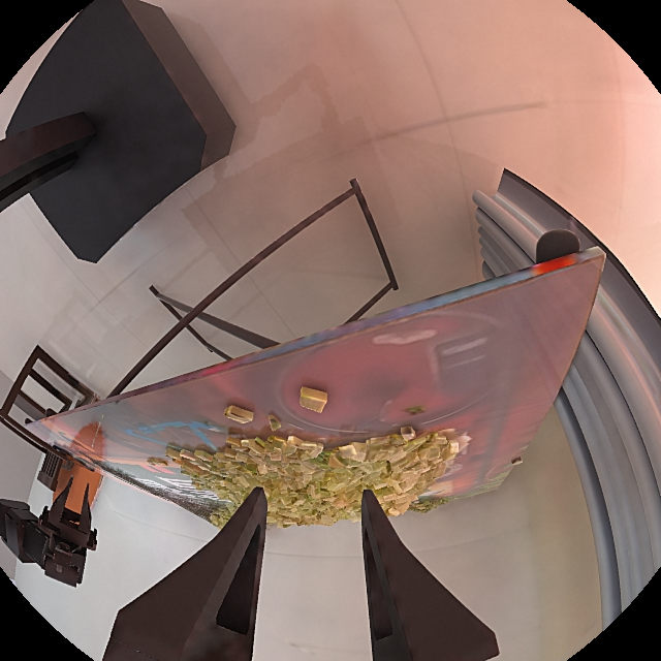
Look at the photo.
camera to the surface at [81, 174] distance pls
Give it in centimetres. 43.3 cm.
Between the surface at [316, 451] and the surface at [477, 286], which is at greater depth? The surface at [316, 451].
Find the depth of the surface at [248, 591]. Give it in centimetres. 6.7 cm.
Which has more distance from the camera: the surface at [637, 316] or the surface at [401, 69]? The surface at [401, 69].
